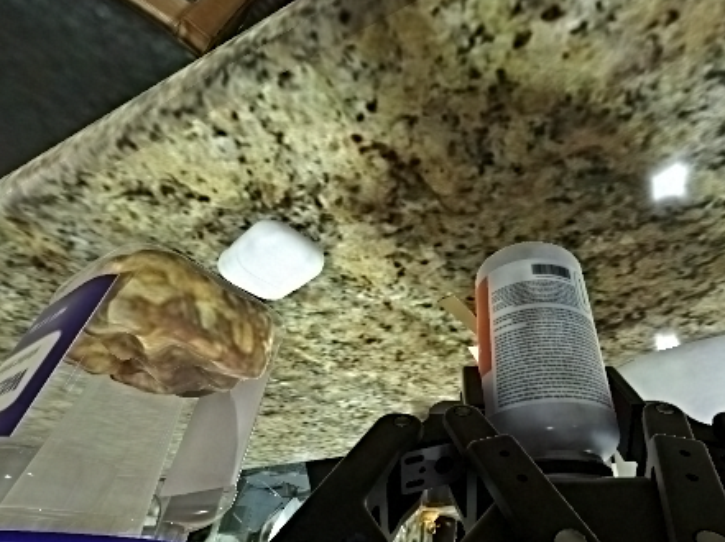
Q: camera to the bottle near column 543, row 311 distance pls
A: About 13 centimetres
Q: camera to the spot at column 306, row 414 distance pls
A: About 50 centimetres
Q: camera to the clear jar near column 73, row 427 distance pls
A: About 21 centimetres
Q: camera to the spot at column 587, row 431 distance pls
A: About 11 centimetres
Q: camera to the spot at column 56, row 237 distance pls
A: About 29 centimetres
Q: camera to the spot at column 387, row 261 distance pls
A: About 26 centimetres
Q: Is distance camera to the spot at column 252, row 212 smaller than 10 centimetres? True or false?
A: False
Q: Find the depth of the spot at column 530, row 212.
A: About 21 centimetres
